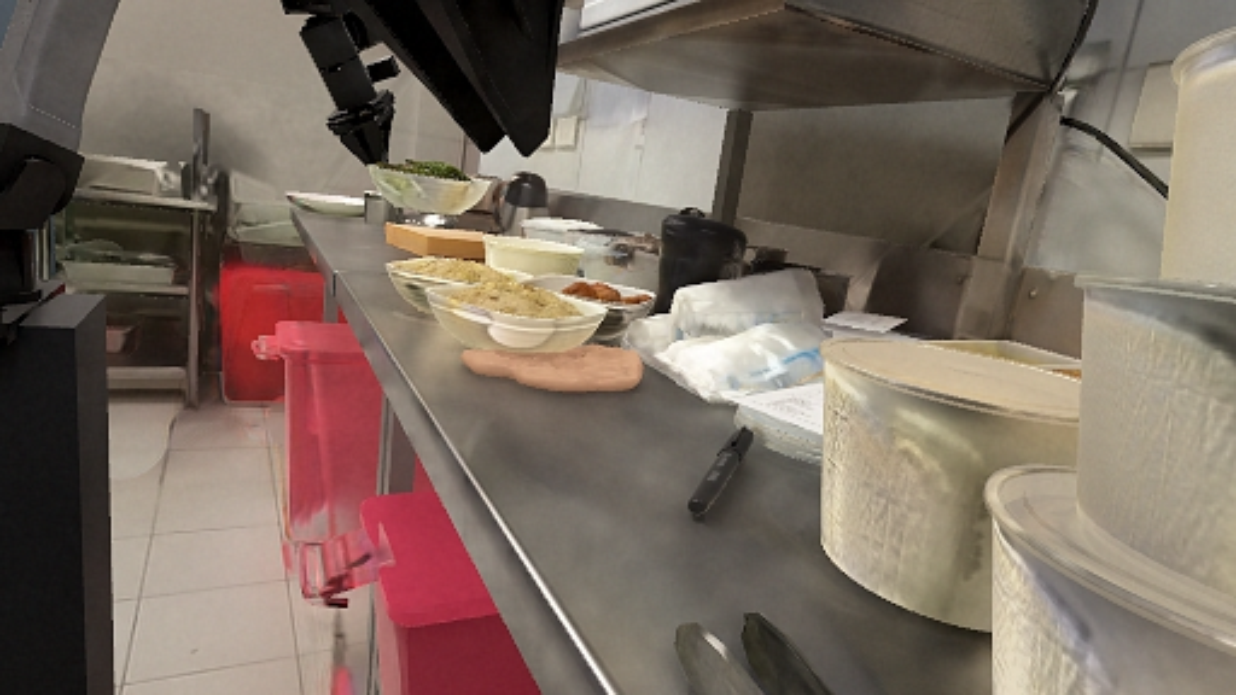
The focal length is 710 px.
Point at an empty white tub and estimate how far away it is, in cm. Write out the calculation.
Position in the image: (537, 259)
Edge pixels: (485, 252), (578, 262)
Span in pixels = √((578 − 485)² + (262 − 252)²) = 94 px
Actual span ≈ 12.3 cm
Depth = focal length × actual span / span in pixels = 710 × 12.3 / 94 = 92.9 cm
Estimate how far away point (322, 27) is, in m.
0.880
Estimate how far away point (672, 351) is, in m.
0.681
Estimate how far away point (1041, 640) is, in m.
0.215
